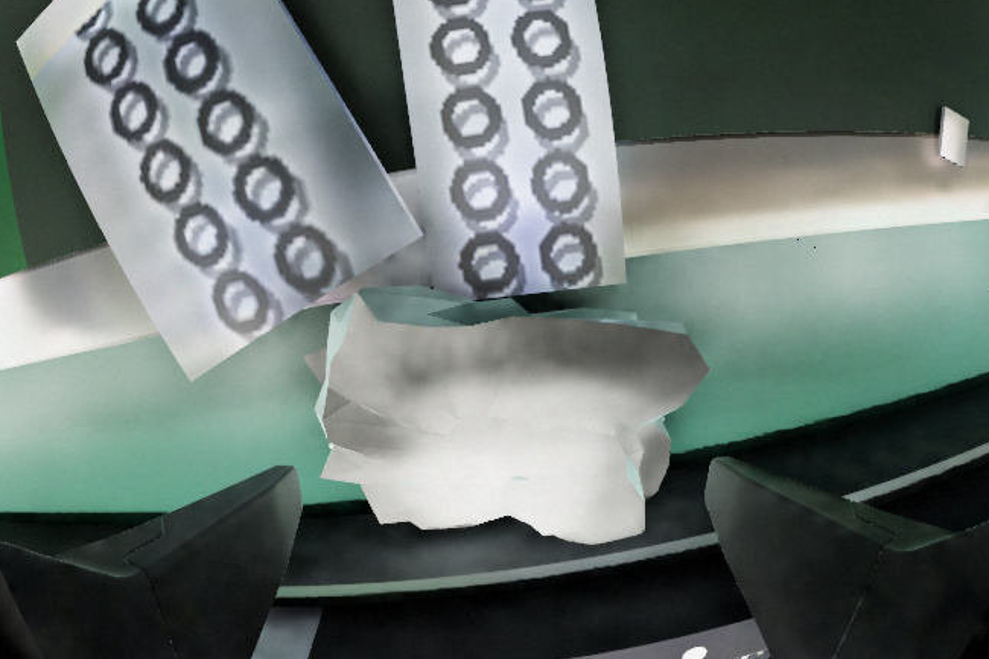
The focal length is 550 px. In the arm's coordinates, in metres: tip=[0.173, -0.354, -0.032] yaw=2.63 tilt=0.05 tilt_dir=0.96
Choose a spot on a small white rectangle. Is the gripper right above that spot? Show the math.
Small white rectangle: at (950, 134)
Where the gripper would land: (505, 462)
Offset right in the image ≈ 0.138 m
Offset up in the image ≈ 0.087 m
Image right, in the arm's axes = (cos(yaw), sin(yaw)) = (cos(2.63), sin(2.63)) = (-0.872, 0.490)
Image up, in the arm's axes = (-sin(yaw), cos(yaw)) = (-0.490, -0.872)
Move = offset right * image right + offset up * image up = 0.138 * (-0.872, 0.490) + 0.087 * (-0.490, -0.872) = (-0.163, -0.008) m
Goal = tip + move = (0.173, -0.354) + (-0.163, -0.008) = (0.010, -0.362) m
Distance to move = sqrt((-0.163)^2 + (-0.008)^2) = 0.163 m
Lined up (within 0.02 m)? 0.163 >= 0.02, so no
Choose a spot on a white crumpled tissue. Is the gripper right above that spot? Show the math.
White crumpled tissue: at (556, 428)
Where the gripper would land: (505, 462)
Offset right in the image ≈ 0.011 m
Offset up in the image ≈ 0.006 m
Image right, in the arm's axes = (cos(yaw), sin(yaw)) = (cos(2.63), sin(2.63)) = (-0.872, 0.490)
Image up, in the arm's axes = (-sin(yaw), cos(yaw)) = (-0.490, -0.872)
Move = offset right * image right + offset up * image up = 0.011 * (-0.872, 0.490) + 0.006 * (-0.490, -0.872) = (-0.013, 0.000) m
Goal = tip + move = (0.173, -0.354) + (-0.013, 0.000) = (0.160, -0.354) m
Distance to move = sqrt((-0.013)^2 + 0.000^2) = 0.013 m
Lined up (within 0.02 m)? 0.013 < 0.02, so yes
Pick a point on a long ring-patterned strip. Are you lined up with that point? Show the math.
Long ring-patterned strip: at (498, 82)
Where the gripper would land: (505, 462)
Offset right in the image ≈ -0.001 m
Offset up in the image ≈ 0.083 m
Image right, in the arm's axes = (cos(yaw), sin(yaw)) = (cos(2.63), sin(2.63)) = (-0.872, 0.490)
Image up, in the arm's axes = (-sin(yaw), cos(yaw)) = (-0.490, -0.872)
Move = offset right * image right + offset up * image up = -0.001 * (-0.872, 0.490) + 0.083 * (-0.490, -0.872) = (-0.040, -0.073) m
Goal = tip + move = (0.173, -0.354) + (-0.040, -0.073) = (0.133, -0.427) m
Distance to move = sqrt((-0.040)^2 + (-0.073)^2) = 0.083 m
Lined up (within 0.02 m)? 0.083 >= 0.02, so no
